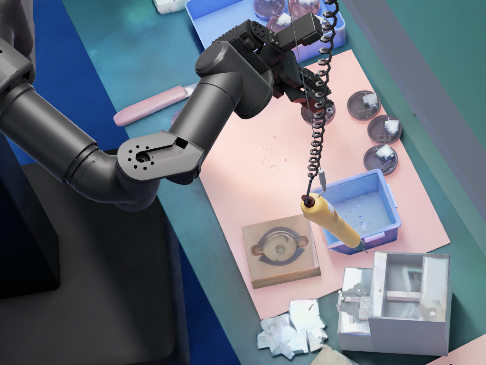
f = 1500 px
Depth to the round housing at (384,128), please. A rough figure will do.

2.8 m

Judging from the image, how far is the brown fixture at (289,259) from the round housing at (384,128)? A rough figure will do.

0.3 m

